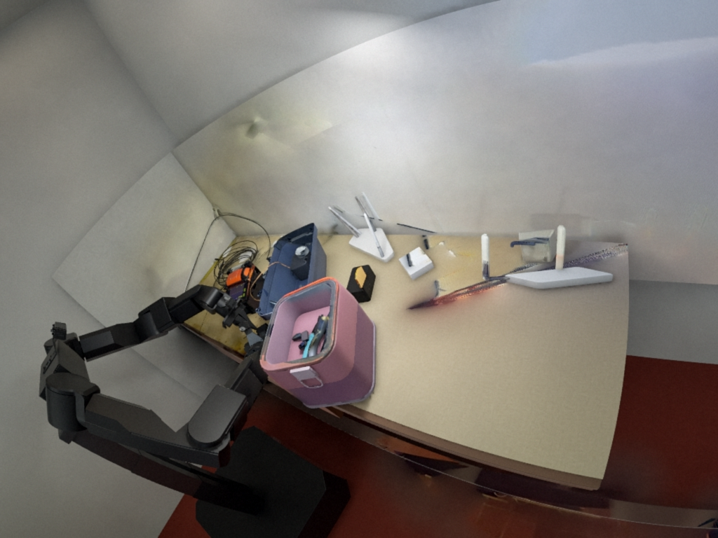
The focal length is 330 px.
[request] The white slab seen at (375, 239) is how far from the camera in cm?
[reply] 102.9 cm
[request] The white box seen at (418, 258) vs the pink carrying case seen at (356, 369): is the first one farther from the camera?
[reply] Yes
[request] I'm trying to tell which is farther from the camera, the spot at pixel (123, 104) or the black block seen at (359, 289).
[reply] The spot at pixel (123, 104)
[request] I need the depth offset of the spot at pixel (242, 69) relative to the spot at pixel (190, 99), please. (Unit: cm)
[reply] -24.2 cm
